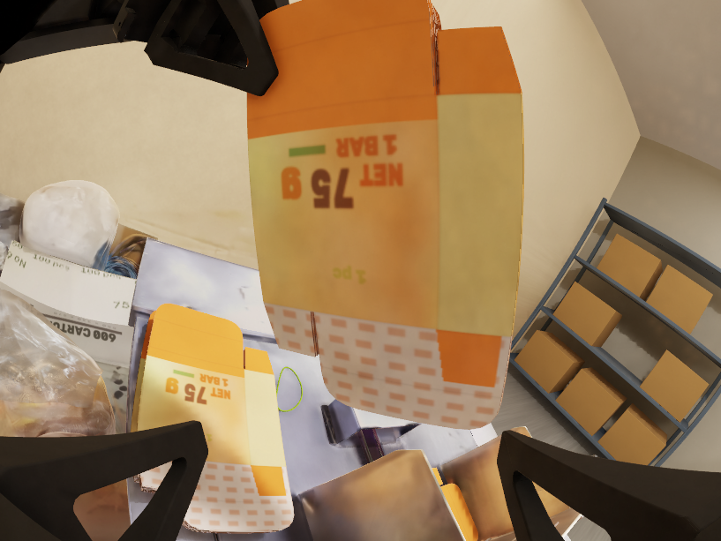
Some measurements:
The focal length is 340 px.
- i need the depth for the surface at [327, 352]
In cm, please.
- 16.5 cm
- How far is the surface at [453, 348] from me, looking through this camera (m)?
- 0.136 m
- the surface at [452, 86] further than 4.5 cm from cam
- yes
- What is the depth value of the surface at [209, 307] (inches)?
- 14.1 in
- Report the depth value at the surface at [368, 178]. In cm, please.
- 13.0 cm
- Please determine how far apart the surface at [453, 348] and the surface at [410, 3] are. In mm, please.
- 140 mm
